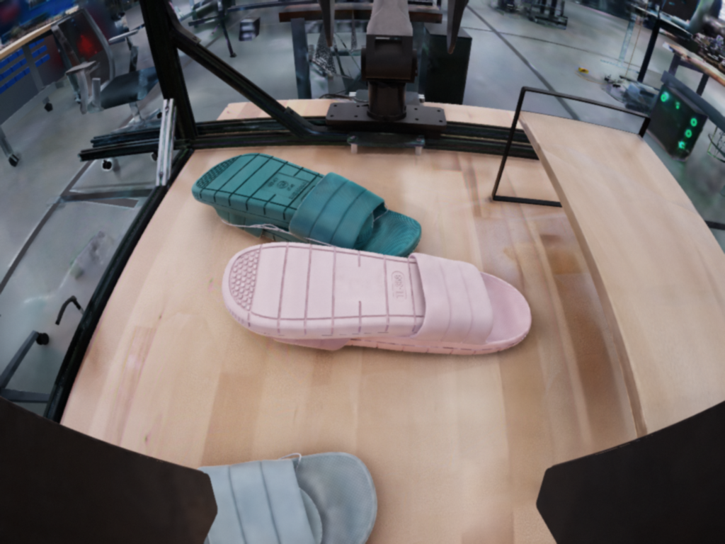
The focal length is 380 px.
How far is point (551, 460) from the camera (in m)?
0.292
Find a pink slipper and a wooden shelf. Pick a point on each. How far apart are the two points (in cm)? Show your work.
Pink slipper: at (459, 326), depth ≈ 33.1 cm
Wooden shelf: at (629, 205), depth ≈ 30.1 cm
Difference across the image ≈ 21.0 cm
Depth difference = 33.1 - 30.1 = 3.0 cm
Distance = √(difference across the image² + depth difference²) = √(21.0² + 3.0²) = 21.2 cm
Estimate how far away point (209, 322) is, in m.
0.391
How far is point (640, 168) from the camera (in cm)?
34.6
